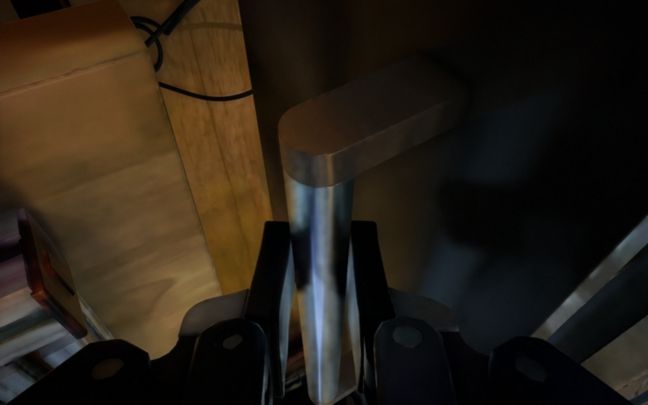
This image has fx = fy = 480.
Estimate the camera's range to pixel 647,285. Measure in cm. 39.6 cm.
please estimate depth for pixel 288,285
Measure in cm. 10.9 cm.
How far is pixel 482,58 from pixel 444,129 (cm)? 1.4 cm.
Distance of pixel 482,58 from the lens (cm)? 7.7 cm.
Is pixel 544,345 at less than 10 cm from the camera? (yes/no) Yes.
